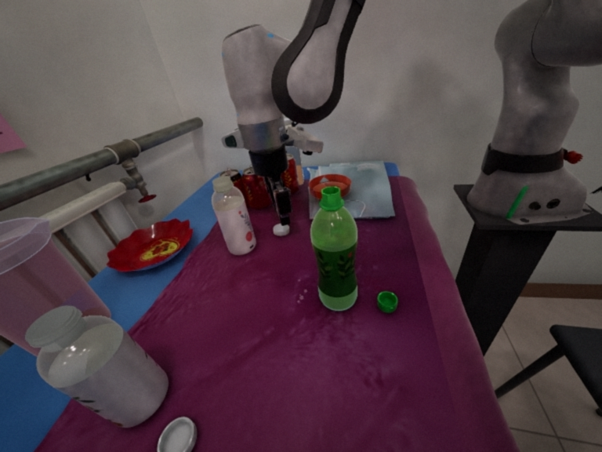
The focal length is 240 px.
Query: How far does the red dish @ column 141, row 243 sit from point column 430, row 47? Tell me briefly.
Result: Best guess: 982 millimetres.
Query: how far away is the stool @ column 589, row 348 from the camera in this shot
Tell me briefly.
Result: Depth: 562 millimetres.
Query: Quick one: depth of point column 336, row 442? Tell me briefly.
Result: Maybe 259 millimetres.
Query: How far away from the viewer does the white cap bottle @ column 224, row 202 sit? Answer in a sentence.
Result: Its depth is about 470 millimetres.
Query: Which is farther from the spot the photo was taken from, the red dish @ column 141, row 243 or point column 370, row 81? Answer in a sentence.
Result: Point column 370, row 81 is deeper.
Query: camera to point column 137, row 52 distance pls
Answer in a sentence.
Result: I'd say 744 millimetres.
